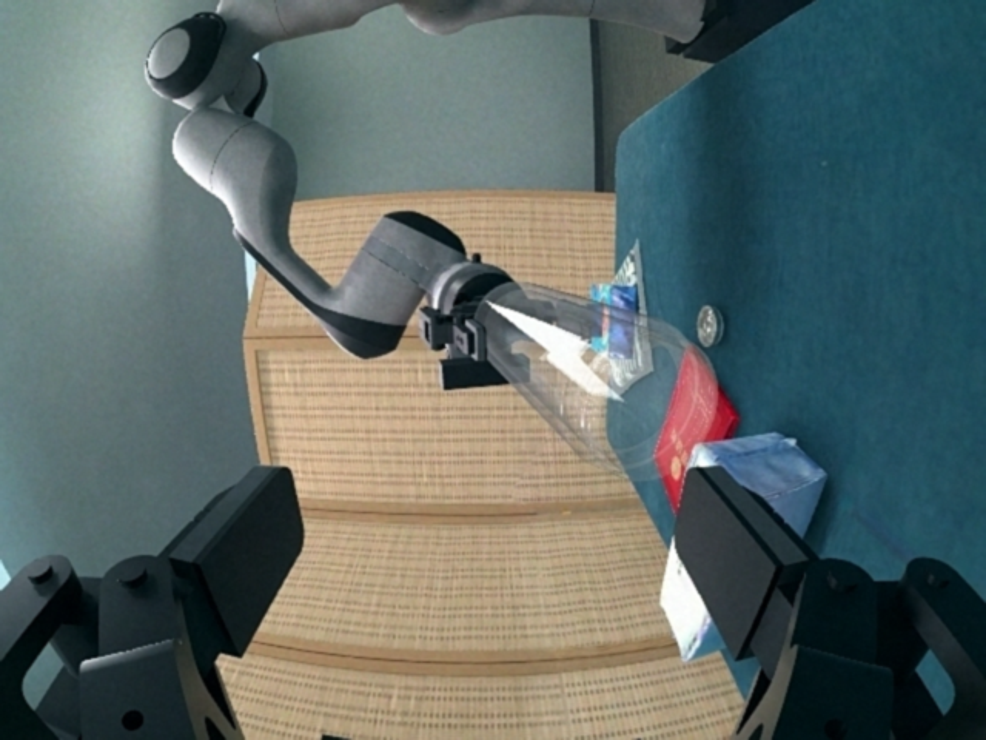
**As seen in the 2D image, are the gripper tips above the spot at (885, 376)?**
No

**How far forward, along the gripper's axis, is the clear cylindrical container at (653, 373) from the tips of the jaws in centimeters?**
12.0 centimetres

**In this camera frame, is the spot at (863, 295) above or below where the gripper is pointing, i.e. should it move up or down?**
Up

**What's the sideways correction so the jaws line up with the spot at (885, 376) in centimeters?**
Right by 28.1 centimetres

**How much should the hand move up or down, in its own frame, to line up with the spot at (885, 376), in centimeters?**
Down by 1.4 centimetres

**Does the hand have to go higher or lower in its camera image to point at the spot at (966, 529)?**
Down

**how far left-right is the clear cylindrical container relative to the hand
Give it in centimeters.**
Right by 8.1 centimetres

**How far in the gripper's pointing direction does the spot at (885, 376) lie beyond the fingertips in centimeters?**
14.2 centimetres

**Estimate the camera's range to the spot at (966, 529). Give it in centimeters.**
14.9 centimetres

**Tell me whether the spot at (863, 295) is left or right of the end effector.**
Right

